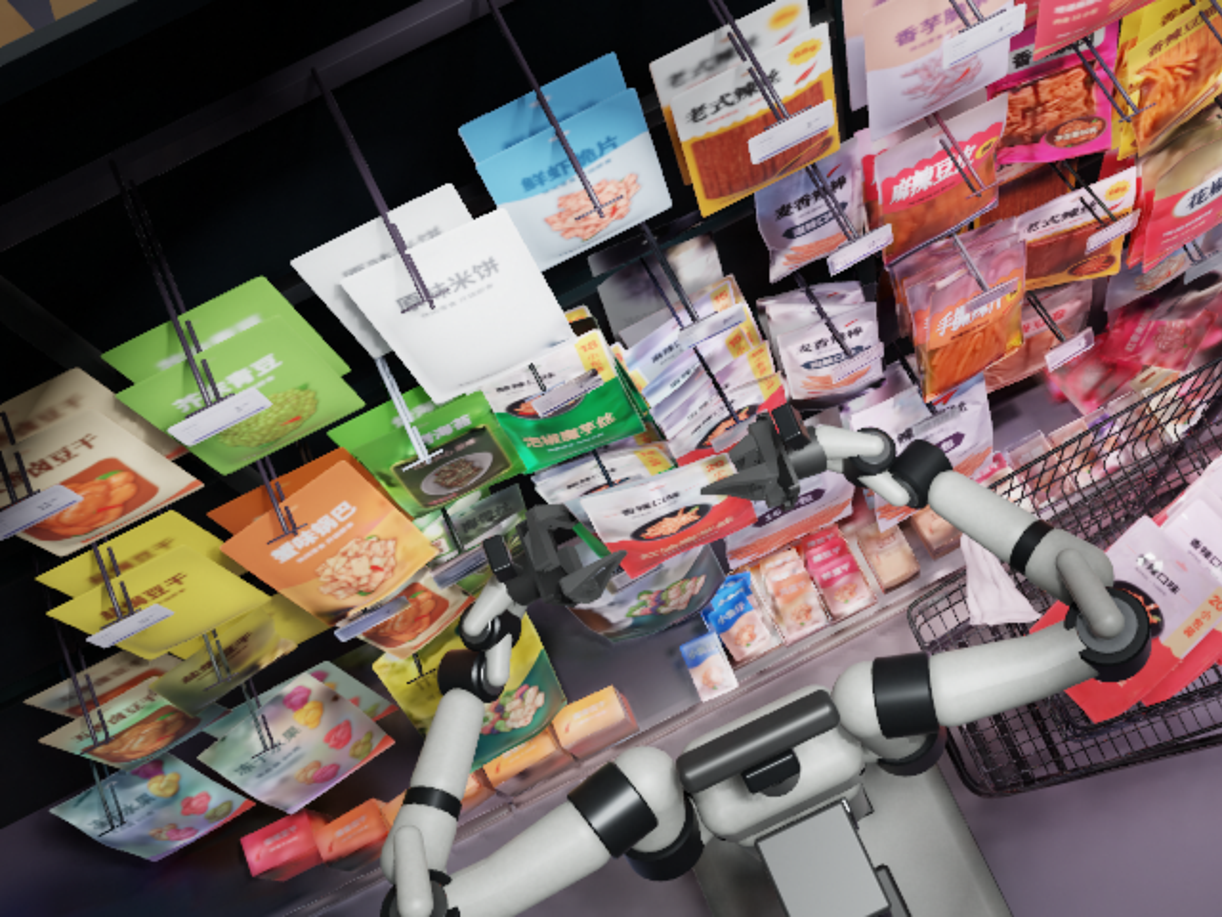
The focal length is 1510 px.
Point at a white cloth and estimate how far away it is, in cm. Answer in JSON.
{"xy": [988, 608], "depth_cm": 202.9}
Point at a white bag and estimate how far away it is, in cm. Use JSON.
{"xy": [510, 319], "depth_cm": 154.8}
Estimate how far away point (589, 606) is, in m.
2.479
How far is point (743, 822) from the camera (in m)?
1.684
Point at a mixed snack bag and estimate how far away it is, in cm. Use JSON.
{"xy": [337, 738], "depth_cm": 238.3}
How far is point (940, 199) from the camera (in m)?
1.866
